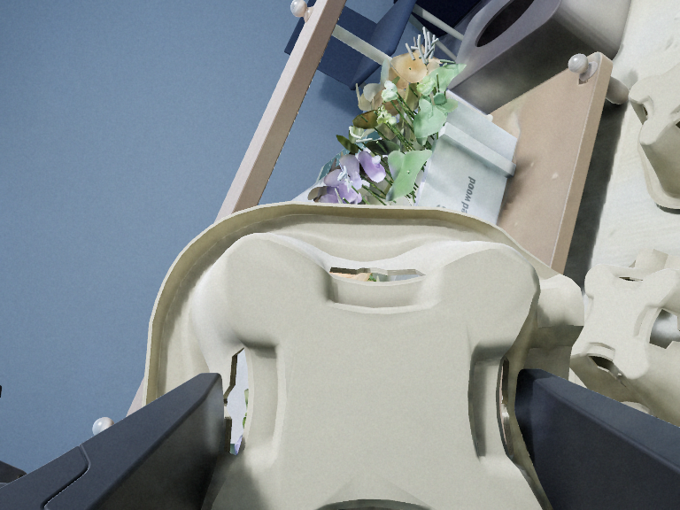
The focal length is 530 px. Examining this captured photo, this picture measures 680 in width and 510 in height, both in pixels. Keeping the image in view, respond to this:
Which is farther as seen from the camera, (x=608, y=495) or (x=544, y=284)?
(x=544, y=284)

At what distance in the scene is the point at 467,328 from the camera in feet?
0.319

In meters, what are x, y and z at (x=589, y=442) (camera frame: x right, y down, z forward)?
(0.038, 0.029, 0.082)

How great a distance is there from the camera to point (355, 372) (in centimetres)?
9.4

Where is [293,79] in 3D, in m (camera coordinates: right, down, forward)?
(-0.031, -0.118, 0.358)

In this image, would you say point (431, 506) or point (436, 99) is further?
point (436, 99)

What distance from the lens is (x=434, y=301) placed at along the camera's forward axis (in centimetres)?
9.9

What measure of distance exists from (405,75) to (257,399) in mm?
376

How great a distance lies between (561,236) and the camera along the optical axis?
371 mm

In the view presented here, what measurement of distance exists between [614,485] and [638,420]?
10 millimetres

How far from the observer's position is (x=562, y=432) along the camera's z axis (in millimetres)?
89

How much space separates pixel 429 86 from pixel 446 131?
0.149ft

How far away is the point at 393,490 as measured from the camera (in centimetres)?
8.9

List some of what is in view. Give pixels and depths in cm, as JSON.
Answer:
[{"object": "white planter", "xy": [434, 165], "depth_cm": 42.7}]

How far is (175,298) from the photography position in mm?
142

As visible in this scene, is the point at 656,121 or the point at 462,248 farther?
the point at 656,121

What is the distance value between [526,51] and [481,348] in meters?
0.459

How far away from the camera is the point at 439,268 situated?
10.0 centimetres
